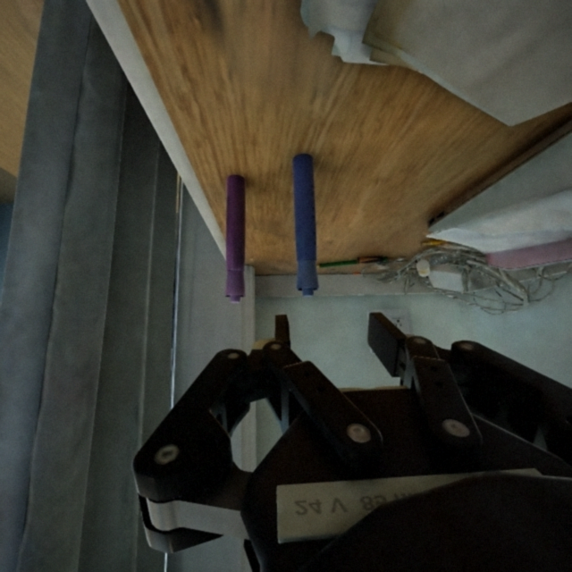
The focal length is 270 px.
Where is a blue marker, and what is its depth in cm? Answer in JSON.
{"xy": [302, 168], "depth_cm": 22.4}
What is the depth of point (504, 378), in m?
0.101
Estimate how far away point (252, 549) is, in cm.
6.3
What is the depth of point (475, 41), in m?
0.133
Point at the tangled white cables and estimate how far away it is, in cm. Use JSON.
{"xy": [477, 262], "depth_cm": 46.6}
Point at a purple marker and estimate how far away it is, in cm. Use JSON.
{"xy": [238, 221], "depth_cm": 24.7}
